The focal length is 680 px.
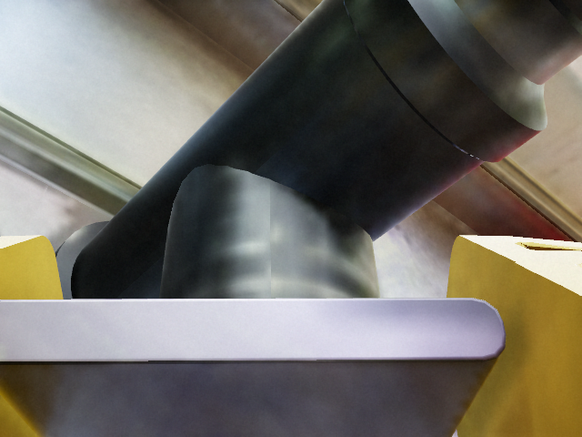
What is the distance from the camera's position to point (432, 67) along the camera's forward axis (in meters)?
0.105

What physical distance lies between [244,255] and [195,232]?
14 millimetres

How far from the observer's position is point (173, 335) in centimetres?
4.7

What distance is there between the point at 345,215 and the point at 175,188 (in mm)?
37

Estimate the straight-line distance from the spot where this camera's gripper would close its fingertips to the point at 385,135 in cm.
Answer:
4.9

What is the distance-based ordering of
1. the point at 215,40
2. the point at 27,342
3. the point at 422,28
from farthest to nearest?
the point at 215,40 → the point at 422,28 → the point at 27,342

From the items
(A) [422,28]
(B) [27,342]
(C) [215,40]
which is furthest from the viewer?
(C) [215,40]

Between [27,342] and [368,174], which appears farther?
[368,174]

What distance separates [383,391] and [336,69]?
0.074 metres

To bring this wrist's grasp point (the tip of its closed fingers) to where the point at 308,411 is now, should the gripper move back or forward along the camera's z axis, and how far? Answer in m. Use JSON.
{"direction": "back", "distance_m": 0.020}

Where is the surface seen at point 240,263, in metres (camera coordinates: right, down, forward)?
(-0.008, 0.007, 0.112)

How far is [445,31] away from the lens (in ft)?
0.342

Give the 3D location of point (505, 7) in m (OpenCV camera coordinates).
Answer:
(0.033, -0.032, 0.103)

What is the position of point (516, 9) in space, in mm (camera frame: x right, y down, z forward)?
(34, -32, 103)

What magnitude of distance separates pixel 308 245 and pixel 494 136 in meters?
0.036

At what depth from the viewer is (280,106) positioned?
0.122m

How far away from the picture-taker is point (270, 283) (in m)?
0.108

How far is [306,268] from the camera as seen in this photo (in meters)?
0.112

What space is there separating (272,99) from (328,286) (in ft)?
0.119

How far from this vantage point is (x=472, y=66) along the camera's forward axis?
105 millimetres

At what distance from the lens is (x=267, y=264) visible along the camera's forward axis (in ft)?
0.365

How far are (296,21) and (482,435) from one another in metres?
0.252

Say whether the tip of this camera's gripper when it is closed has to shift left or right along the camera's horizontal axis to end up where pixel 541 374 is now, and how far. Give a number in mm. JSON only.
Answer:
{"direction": "right", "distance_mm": 21}

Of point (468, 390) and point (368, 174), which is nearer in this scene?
point (468, 390)

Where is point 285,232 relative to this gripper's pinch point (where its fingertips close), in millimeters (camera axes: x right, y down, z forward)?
(3, -4, 42)

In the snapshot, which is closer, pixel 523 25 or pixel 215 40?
pixel 523 25
